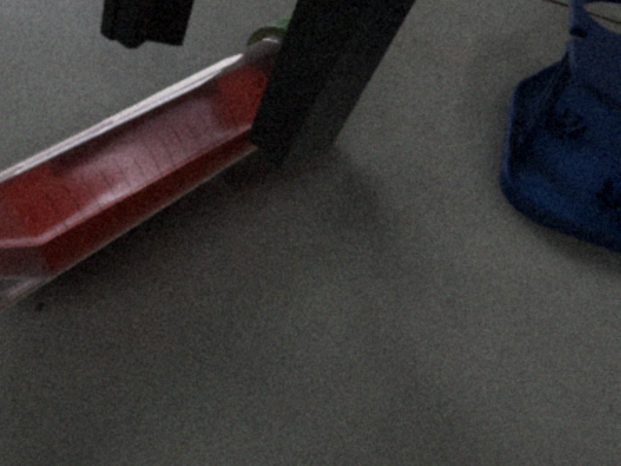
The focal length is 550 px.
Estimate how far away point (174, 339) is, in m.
0.13
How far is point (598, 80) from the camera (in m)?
0.14
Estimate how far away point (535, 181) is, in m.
0.17
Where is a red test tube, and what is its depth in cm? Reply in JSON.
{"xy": [18, 238], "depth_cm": 11.2}
